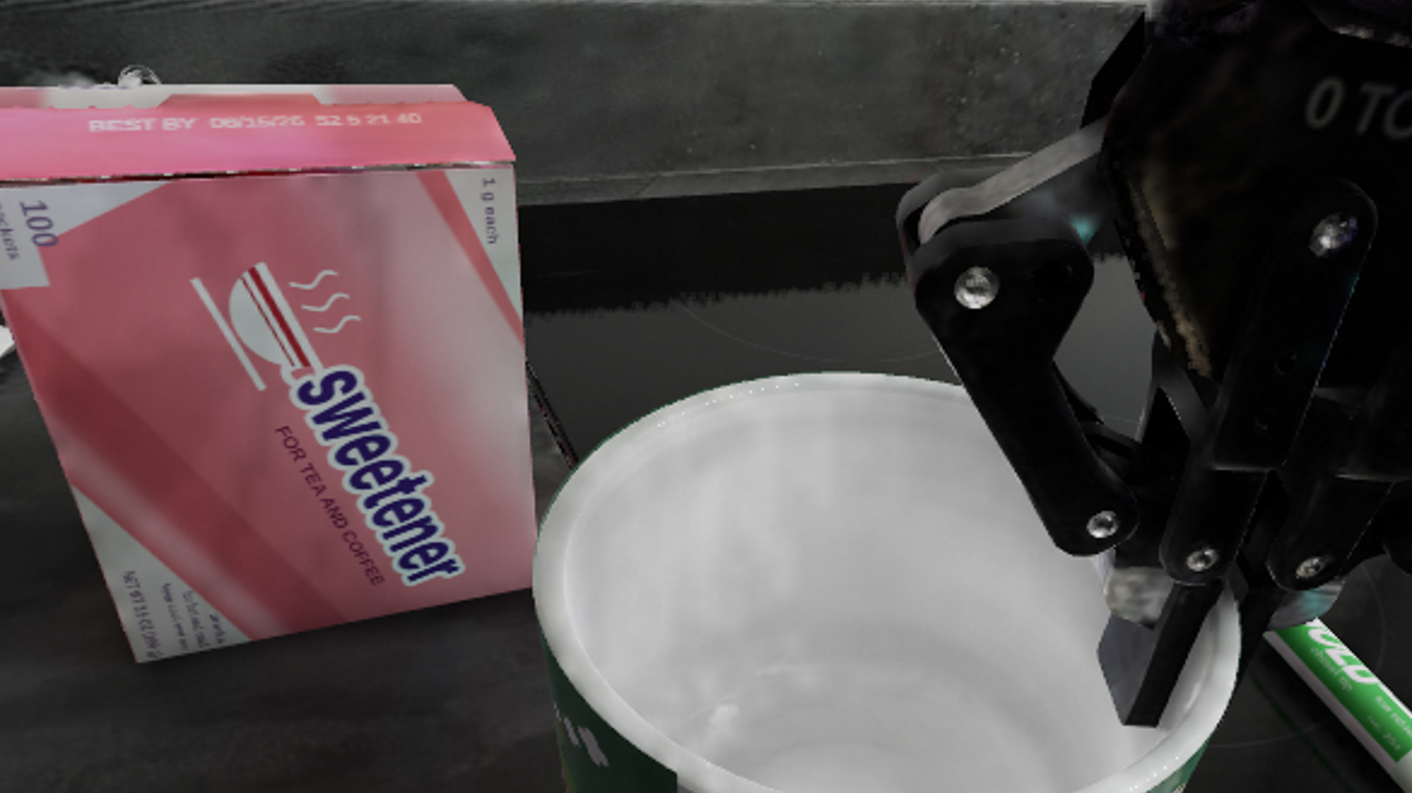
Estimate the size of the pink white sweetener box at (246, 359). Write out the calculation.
Real size: about 16.1 cm
Endpoints: (230, 84), (263, 638)
Size in the image = sqrt((263 - 230)^2 + (638 - 84)^2) = 555 px
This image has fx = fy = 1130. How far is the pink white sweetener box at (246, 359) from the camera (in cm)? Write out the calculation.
Depth = focal length * real size / size in the image = 1130 * 16.1 / 555 = 32.8 cm
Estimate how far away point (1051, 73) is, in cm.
77.9
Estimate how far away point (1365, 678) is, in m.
0.37
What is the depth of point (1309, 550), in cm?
18.3
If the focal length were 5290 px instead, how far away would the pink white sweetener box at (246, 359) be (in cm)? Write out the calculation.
Depth = focal length * real size / size in the image = 5290 * 16.1 / 555 = 153.5 cm
